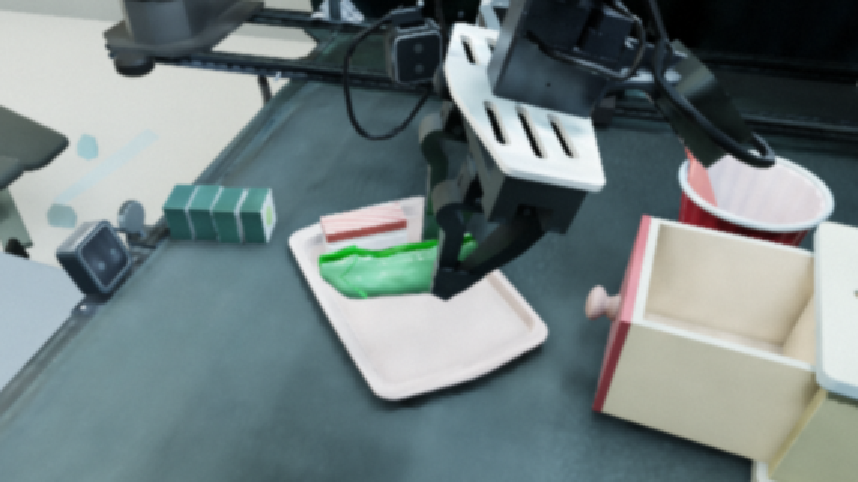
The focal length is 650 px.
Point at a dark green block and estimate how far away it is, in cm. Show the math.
Pixel: (181, 204)
Endpoints: (177, 238), (181, 185)
Apparent size = sqrt((181 - 177)**2 + (238 - 185)**2) = 53 px
Actual size ~ 5.0 cm
Depth = focal length * actual size / apparent size = 650 * 5.0 / 53 = 61.3 cm
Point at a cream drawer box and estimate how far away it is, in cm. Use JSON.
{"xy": [750, 341], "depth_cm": 48.5}
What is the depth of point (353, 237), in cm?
56.2
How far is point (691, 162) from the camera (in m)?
0.484
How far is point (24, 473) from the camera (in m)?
0.422
